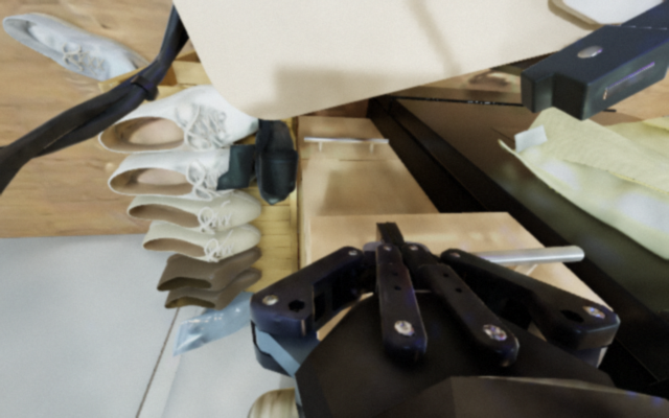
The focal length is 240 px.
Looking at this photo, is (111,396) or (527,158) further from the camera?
(111,396)

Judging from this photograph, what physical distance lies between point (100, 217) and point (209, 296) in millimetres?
819

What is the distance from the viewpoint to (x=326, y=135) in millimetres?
640

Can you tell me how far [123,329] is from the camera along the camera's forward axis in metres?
0.754

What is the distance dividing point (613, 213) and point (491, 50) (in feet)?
0.872

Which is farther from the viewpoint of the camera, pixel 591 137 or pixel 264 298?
pixel 591 137

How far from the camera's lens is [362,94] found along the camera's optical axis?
0.126m

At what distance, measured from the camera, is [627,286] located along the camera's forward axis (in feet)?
0.636

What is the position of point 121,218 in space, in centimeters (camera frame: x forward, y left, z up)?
(101.0, 90.3, -4.2)

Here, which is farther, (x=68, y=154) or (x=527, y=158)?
(x=68, y=154)

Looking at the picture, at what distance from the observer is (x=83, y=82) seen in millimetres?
699

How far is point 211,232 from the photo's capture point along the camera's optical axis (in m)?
0.461

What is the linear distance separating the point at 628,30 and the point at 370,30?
0.111 m

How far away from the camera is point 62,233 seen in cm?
101.5

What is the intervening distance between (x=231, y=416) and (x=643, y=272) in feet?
2.762

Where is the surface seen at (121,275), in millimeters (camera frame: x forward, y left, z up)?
(900, 804, -251)

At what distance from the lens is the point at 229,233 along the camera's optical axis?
49.8 cm

